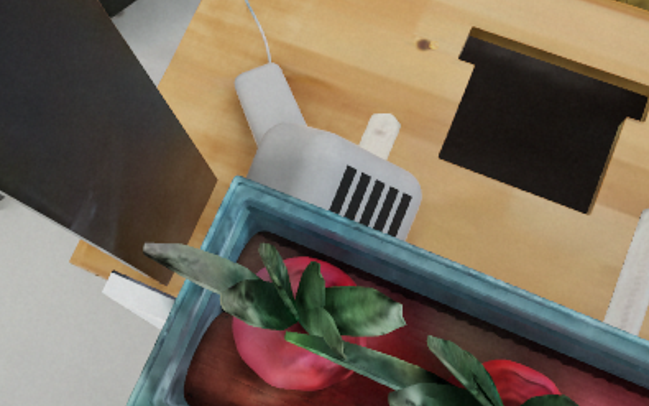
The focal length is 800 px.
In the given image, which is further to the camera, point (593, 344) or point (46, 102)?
point (593, 344)

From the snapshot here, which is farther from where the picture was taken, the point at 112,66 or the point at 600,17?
the point at 600,17

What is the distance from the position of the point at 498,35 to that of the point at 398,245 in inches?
10.01

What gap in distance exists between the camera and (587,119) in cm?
61.4

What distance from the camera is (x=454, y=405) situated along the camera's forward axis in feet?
0.803

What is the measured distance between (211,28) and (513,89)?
0.239 metres

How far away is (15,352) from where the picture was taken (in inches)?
40.63

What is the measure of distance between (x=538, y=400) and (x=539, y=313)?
50 mm

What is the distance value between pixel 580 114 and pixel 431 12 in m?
0.166

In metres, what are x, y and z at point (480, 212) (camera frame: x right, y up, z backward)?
(0.090, -0.006, -0.474)

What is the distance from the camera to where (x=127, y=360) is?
1026 mm

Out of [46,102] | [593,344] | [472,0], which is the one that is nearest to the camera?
[46,102]

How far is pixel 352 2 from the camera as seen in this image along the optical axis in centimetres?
51.7

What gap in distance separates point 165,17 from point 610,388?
0.987 m

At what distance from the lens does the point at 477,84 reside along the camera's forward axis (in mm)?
632

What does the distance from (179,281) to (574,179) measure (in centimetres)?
40.3

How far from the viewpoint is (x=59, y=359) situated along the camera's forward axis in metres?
1.028

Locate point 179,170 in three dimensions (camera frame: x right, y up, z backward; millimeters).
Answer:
(-75, 17, -409)

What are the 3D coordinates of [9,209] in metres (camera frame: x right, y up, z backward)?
(-0.443, -0.009, -1.088)

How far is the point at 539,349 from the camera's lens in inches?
12.19

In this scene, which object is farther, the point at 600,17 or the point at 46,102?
the point at 600,17

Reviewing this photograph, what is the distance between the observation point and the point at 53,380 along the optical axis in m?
1.021

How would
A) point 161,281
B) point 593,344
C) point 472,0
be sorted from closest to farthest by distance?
point 593,344
point 161,281
point 472,0
